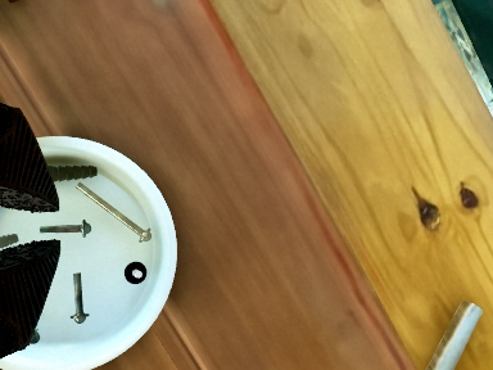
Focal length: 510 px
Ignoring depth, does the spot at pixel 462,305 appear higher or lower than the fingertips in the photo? lower
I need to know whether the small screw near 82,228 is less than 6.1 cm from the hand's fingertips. yes
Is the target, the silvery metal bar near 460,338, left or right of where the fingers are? right
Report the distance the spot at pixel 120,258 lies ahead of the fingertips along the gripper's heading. 4.9 cm
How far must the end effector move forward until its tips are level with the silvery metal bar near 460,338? 33.2 cm
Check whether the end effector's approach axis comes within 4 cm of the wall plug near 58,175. yes
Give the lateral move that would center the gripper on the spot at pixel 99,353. 1.2 cm to the right
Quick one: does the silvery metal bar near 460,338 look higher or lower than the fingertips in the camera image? lower
